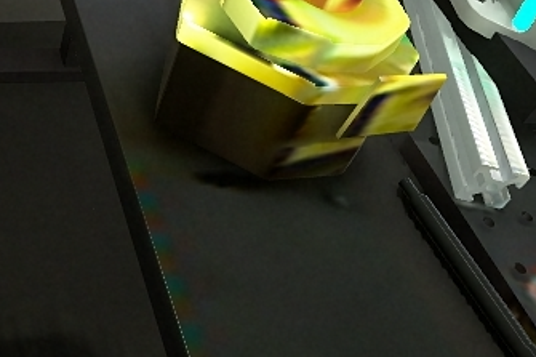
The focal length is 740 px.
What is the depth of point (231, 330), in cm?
27.8
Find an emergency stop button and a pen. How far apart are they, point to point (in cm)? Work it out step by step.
Emergency stop button: at (269, 80), depth ≈ 30.3 cm
Pen: at (471, 280), depth ≈ 32.2 cm
Offset in the image plane ≈ 12.5 cm
Depth offset = 32.2 − 30.3 = 1.9 cm
Distance = √(offset in the image plane² + depth offset²) = √(12.5² + 1.9²) = 12.6 cm
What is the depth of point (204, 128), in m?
0.333
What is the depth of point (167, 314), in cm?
28.0
